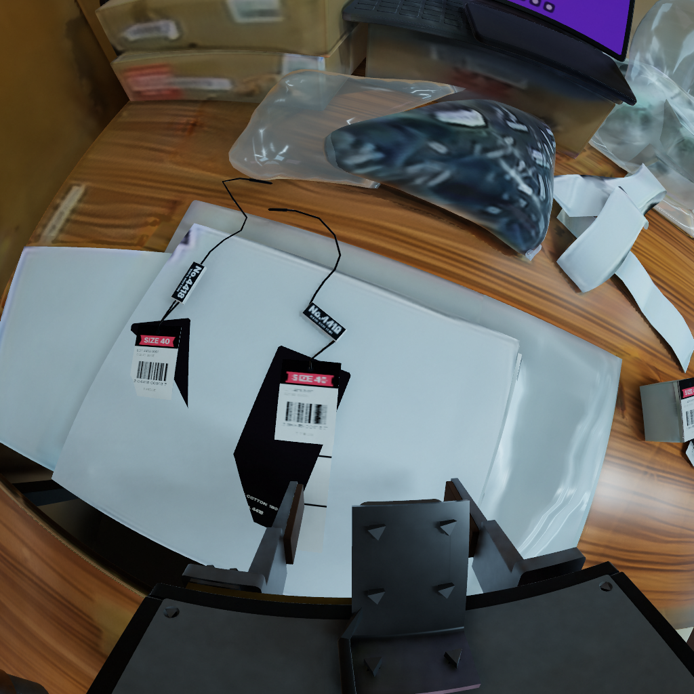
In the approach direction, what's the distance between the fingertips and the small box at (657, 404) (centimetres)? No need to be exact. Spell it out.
six centimetres
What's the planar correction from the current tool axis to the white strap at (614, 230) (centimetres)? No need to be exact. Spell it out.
right by twenty-two centimetres; up by seventeen centimetres
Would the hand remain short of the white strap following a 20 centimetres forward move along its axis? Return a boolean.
false
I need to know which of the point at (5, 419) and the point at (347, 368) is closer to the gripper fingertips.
the point at (347, 368)
